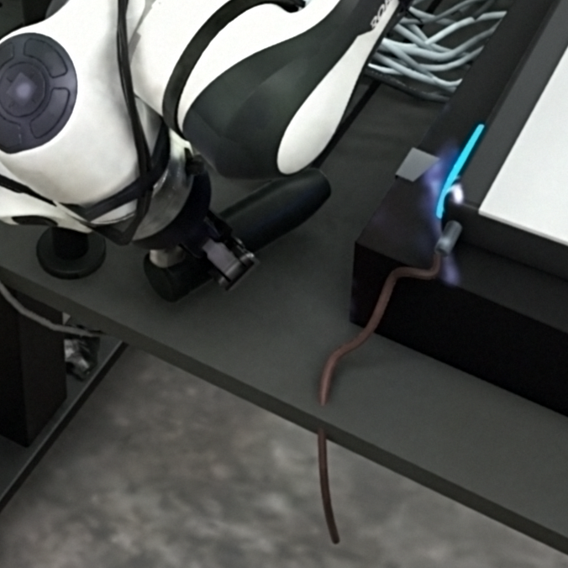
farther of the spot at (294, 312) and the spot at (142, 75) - the spot at (294, 312)
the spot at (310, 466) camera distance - 2.67 m
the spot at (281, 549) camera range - 2.61 m
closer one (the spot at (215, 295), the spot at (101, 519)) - the spot at (215, 295)
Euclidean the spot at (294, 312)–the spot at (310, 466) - 0.97 m
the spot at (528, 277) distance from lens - 1.63 m
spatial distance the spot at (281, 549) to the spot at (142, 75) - 1.26 m
